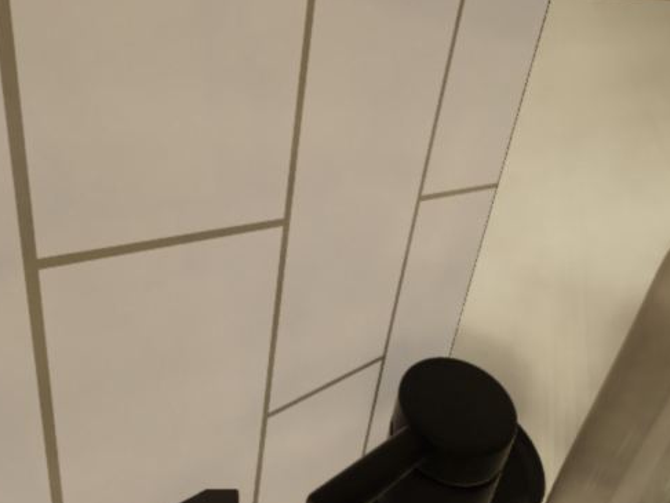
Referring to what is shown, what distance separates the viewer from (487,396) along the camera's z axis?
0.346ft

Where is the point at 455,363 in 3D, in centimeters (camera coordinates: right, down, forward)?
(3.6, 2.8, 11.5)

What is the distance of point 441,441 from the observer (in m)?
0.094

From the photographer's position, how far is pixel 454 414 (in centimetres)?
10.0

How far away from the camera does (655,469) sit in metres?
0.148

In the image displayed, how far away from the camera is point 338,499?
0.085 meters

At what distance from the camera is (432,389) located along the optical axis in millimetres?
106

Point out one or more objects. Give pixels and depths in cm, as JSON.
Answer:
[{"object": "tap lever", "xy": [459, 425], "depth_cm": 9.8}]

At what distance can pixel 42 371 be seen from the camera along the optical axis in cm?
7.2

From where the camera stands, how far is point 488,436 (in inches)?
3.77
